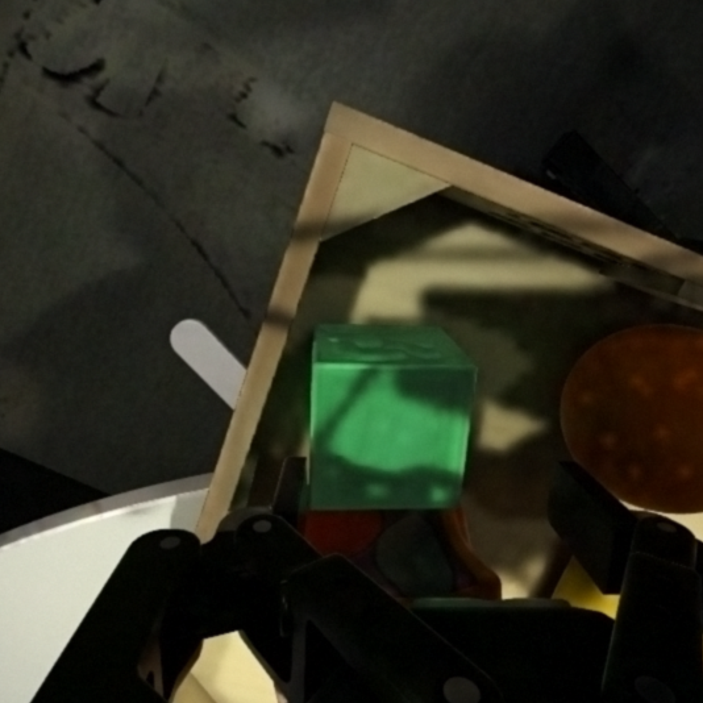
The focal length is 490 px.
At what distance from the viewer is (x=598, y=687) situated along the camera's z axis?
73 mm

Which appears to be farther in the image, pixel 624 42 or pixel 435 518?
pixel 624 42

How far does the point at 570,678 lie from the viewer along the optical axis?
7.5 cm

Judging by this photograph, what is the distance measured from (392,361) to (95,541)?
176 millimetres

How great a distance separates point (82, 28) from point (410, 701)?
3.379ft

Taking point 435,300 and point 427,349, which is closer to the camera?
point 427,349

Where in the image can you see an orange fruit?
(629, 398)

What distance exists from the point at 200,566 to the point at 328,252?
0.128m

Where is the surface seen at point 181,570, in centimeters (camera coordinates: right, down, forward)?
(-3.3, 4.3, 9.6)

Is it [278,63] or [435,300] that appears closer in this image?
[435,300]

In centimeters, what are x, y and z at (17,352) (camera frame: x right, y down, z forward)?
(-63.9, 0.1, 95.6)

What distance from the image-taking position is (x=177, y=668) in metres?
0.100

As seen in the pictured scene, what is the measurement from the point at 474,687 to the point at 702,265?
15.0 cm

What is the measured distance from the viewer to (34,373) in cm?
97.0

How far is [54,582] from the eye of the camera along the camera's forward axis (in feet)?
0.798

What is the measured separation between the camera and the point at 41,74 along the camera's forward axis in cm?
82.0

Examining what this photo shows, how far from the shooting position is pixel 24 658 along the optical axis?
0.841 ft

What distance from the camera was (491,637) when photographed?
8.3cm

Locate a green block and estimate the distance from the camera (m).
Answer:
(374,448), 0.167 m
